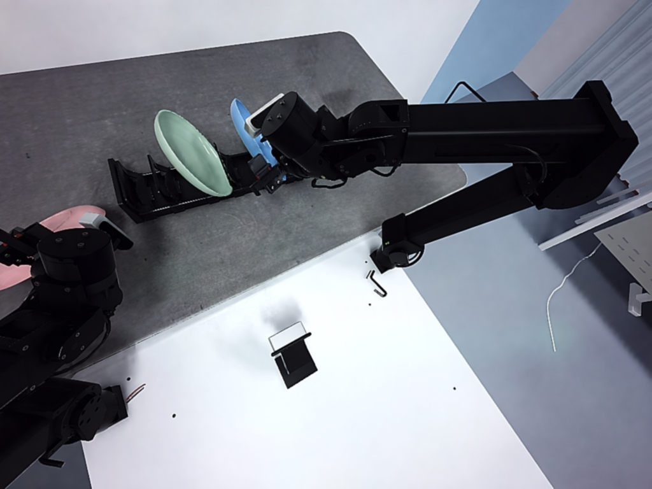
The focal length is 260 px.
Between the green plate at (170, 126) and the surface at (475, 368), the more distant from the lens is the surface at (475, 368).
In this image, the depth of the surface at (94, 443) is roughly 410 millimeters.
From where the picture was taken, the surface at (200, 233) is about 582 millimeters away.
The z-distance from the camera to the surface at (402, 356) is 554 millimeters.
Along the camera's viewing axis, the surface at (30, 435) is 269 millimeters out.
